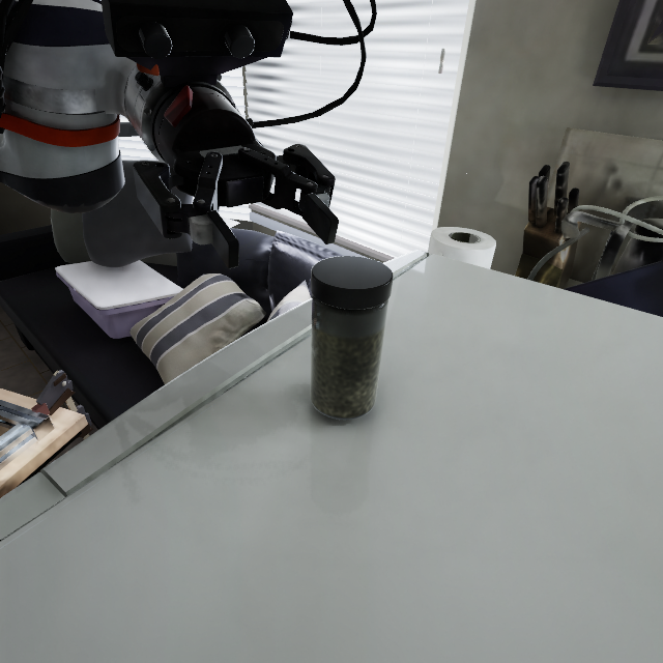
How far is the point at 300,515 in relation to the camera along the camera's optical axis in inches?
8.35

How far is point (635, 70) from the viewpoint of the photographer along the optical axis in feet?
3.044

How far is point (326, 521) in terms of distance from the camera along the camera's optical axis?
0.210 metres

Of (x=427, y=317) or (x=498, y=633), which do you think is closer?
(x=498, y=633)

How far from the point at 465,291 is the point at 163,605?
0.350 metres

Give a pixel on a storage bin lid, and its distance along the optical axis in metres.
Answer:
(96,287), 1.711 metres

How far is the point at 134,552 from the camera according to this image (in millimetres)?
194

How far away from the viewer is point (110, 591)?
180 millimetres

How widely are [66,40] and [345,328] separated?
0.330 m

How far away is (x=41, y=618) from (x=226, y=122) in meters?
0.322

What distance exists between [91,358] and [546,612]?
5.701ft

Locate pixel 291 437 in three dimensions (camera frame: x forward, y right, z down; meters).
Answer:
(0.255, -0.023, 0.063)

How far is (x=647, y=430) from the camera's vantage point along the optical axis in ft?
0.882

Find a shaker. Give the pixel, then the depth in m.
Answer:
[352, 356], 0.239 m

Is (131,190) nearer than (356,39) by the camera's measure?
No

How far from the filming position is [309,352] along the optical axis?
32.8cm

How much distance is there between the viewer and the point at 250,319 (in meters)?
1.541

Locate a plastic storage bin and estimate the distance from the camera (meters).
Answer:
[118, 325], 1.666 meters

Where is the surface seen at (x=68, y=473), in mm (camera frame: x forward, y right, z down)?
(225, -137, 74)

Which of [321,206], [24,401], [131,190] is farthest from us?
[131,190]
